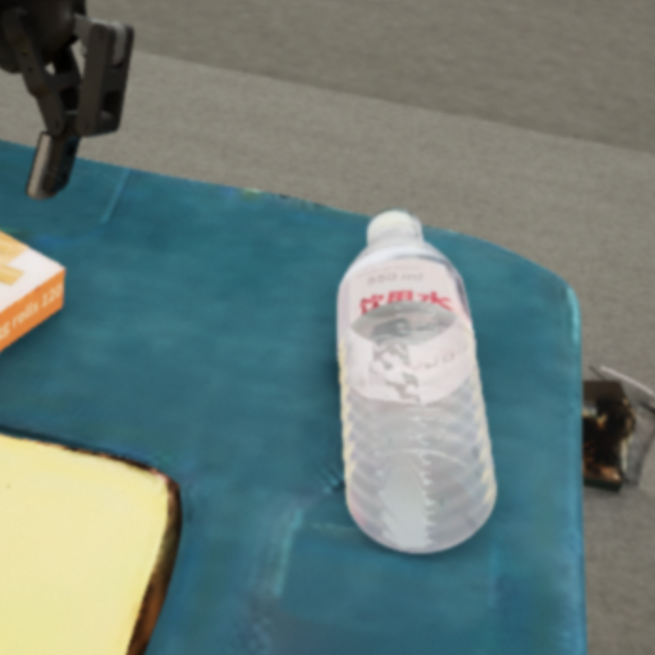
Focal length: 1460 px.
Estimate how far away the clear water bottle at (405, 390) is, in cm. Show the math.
Actual size ≈ 7.0 cm
Endpoints: (340, 396), (481, 384)
Size in pixels = √((481 - 340)² + (396 - 384)²) = 142 px
Depth = focal length × actual size / size in pixels = 1460 × 7.0 / 142 = 72.0 cm
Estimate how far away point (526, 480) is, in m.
0.755
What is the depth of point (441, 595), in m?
0.684
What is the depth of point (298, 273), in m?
0.875
